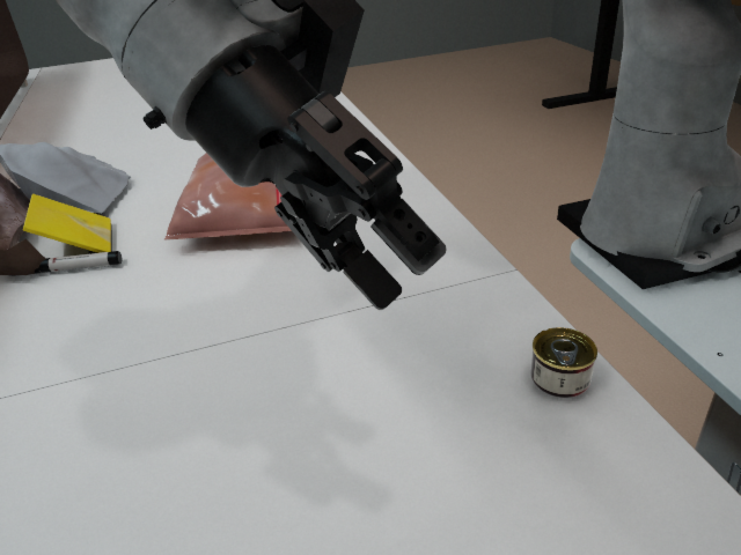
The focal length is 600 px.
I'd like to know the width of the food can at (559, 367). Reply in plain English.
=> 0.050 metres, roughly.
Work out whether the food can at (559, 367) or the yellow slab at (49, 223) is the more distant one. Reply in plain English.
=> The yellow slab is deeper.
